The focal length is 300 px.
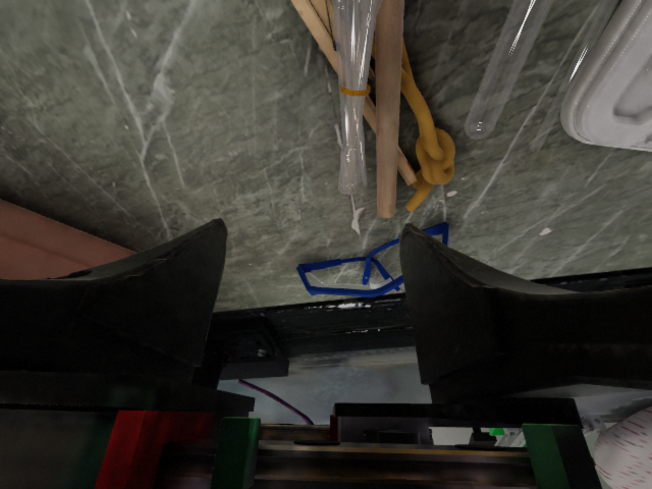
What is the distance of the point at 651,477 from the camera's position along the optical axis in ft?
1.697

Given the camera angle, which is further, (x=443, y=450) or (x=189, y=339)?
(x=189, y=339)

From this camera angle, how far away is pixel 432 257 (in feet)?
0.347

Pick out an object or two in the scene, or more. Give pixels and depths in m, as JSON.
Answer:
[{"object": "safety goggles", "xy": [345, 290], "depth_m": 0.268}, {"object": "yellow rubber tubing", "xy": [431, 149], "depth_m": 0.202}, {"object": "light brown rod", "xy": [387, 162], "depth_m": 0.206}, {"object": "clear test tube", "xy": [525, 14], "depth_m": 0.156}]

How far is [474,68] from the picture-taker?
0.621 ft

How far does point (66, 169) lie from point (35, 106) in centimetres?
5.2

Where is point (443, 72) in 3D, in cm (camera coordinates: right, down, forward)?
(7.6, -11.1, 19.2)

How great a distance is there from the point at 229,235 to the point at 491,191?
0.245m

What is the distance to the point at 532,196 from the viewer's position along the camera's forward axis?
254 mm

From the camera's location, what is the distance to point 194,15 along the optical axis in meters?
0.176

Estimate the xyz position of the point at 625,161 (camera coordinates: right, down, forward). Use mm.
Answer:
(230, -64, 229)

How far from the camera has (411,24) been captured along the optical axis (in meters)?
0.175

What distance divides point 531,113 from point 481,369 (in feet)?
0.675

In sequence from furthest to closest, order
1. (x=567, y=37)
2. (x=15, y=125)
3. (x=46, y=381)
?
1. (x=15, y=125)
2. (x=567, y=37)
3. (x=46, y=381)

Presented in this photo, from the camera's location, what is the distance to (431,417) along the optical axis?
0.236ft

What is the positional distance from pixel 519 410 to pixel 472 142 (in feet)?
0.658

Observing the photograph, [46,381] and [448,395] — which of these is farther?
[448,395]

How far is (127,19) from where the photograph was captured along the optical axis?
17.8 cm
